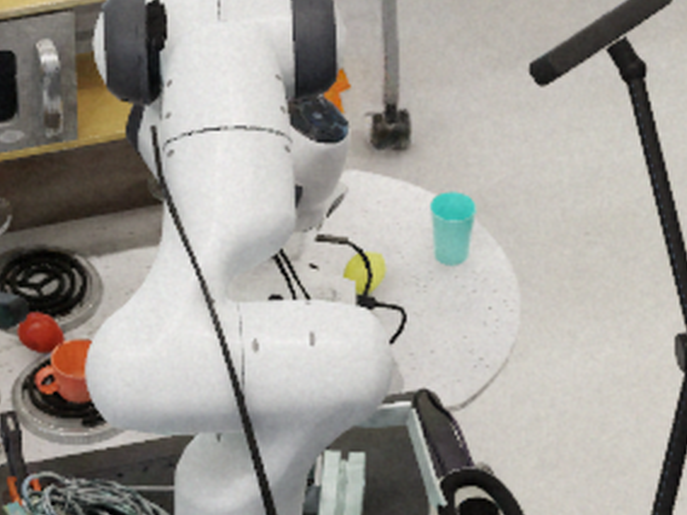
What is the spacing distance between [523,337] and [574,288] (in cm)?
11.2

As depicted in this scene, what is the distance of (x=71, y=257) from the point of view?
14.840 feet

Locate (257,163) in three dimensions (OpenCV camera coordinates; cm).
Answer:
(-7.2, -7.9, 363.2)

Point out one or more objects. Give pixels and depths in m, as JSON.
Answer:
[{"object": "grey cable", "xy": [124, 499], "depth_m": 4.016}, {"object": "teal cup", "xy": [451, 252], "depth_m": 4.535}]

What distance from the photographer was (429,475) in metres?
3.977

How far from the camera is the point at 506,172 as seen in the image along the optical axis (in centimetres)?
554.9

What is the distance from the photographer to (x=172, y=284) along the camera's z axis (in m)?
3.601

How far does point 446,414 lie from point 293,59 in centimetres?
51.7

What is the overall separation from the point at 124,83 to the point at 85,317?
0.751 metres

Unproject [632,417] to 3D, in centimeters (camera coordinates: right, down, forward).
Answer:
(34.8, 19.2, 520.9)

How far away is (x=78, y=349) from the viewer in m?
4.372

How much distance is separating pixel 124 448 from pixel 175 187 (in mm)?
547

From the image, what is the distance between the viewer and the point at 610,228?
17.948 ft

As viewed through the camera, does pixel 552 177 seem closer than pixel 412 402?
No

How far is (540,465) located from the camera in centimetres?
514.3

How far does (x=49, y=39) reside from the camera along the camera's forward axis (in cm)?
422.2
